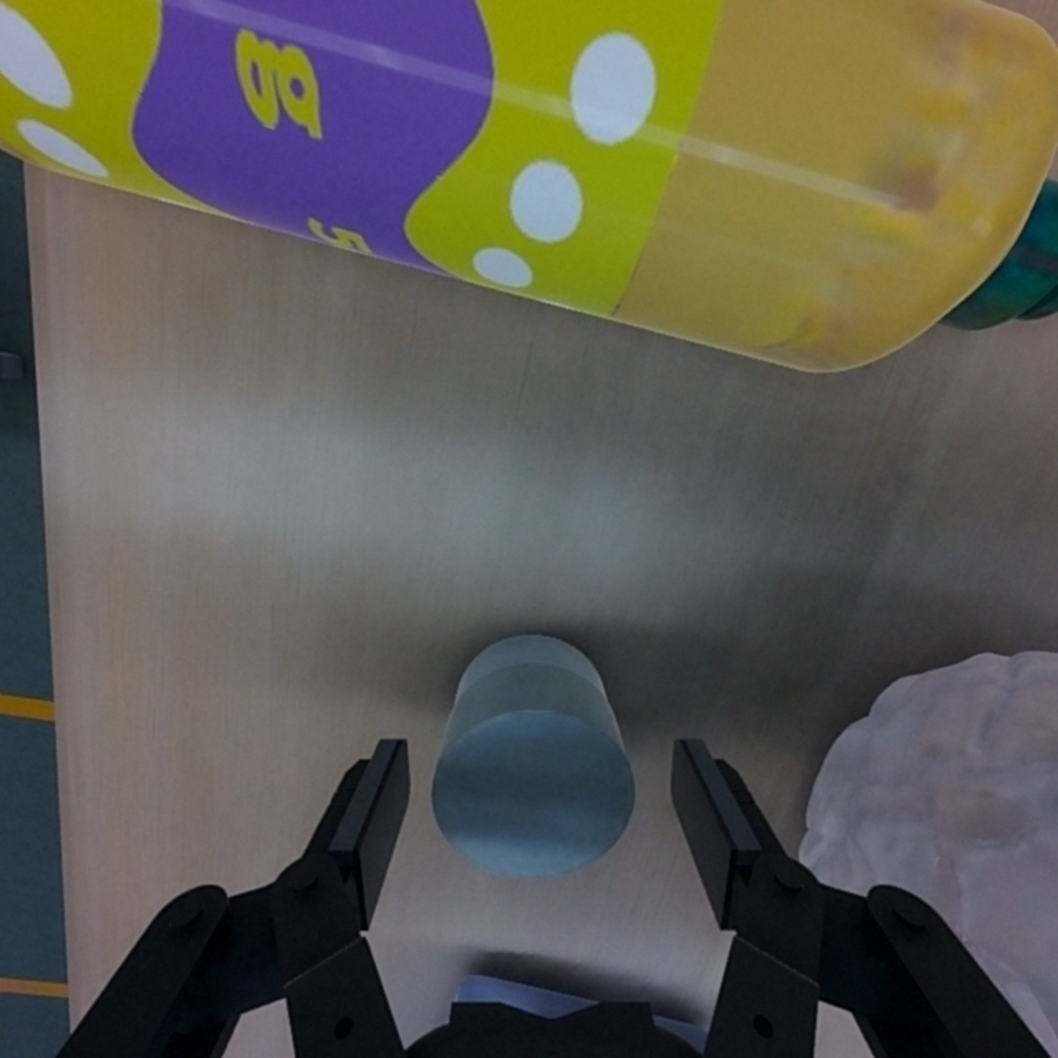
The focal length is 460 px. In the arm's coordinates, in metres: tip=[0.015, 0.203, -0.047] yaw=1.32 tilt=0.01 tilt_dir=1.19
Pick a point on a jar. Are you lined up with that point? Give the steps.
Jar: at (506, 648)
Going straight down, the gripper lands at: (538, 715)
Gap right in the image ≈ -0.010 m
Gap up in the image ≈ 0.025 m
Image right, in the arm's axes = (cos(yaw), sin(yaw)) = (cos(1.32), sin(1.32)) = (0.248, 0.969)
Image up, in the arm's axes = (-sin(yaw), cos(yaw)) = (-0.969, 0.248)
Move = gap right × image right + gap up × image up = -0.010 × (0.248, 0.969) + 0.025 × (-0.969, 0.248) = (-0.027, -0.003) m
Goal = tip + move = (0.015, 0.203) + (-0.027, -0.003) = (-0.012, 0.200) m
Length of the move = √((-0.027)² + (-0.003)²) = 0.027 m
Lined up (within 0.02 m)? 0.027 ≥ 0.02, so no
